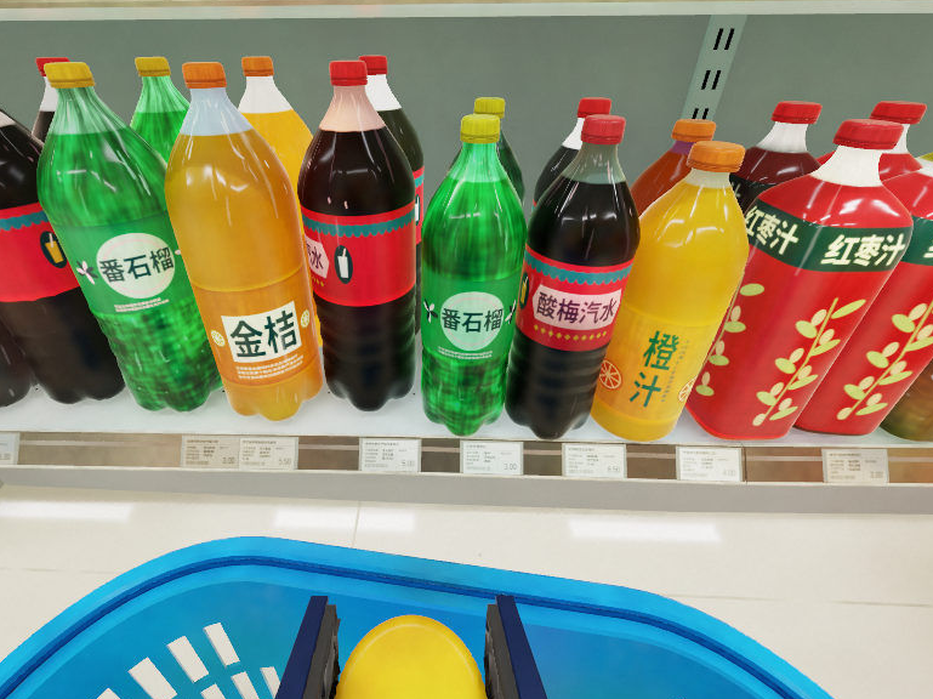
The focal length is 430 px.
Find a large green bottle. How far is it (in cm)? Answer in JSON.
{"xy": [468, 290], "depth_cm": 34.2}
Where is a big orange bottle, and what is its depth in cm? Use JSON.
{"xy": [211, 226], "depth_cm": 33.4}
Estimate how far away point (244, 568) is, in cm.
24.3
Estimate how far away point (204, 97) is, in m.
0.32
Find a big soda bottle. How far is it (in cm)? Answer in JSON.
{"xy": [354, 257], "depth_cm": 36.3}
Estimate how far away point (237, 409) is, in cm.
45.1
